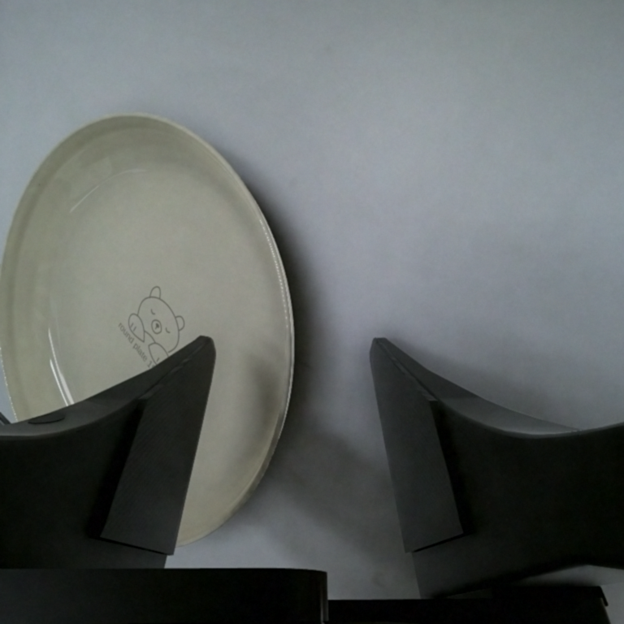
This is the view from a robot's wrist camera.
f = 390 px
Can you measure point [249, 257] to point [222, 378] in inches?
Measured in 3D, the distance from point [249, 257] to point [222, 378] is 2.3 inches.

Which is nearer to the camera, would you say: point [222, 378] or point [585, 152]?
Of point [585, 152] and point [222, 378], the one nearer the lens is point [585, 152].

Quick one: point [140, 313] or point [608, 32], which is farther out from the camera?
Of point [608, 32] and point [140, 313], the more remote from the camera is point [140, 313].

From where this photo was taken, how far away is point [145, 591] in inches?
Point [145, 591] appears at a camera distance of 1.0 inches.

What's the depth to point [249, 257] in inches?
The camera depth at point [249, 257] is 6.9 inches.

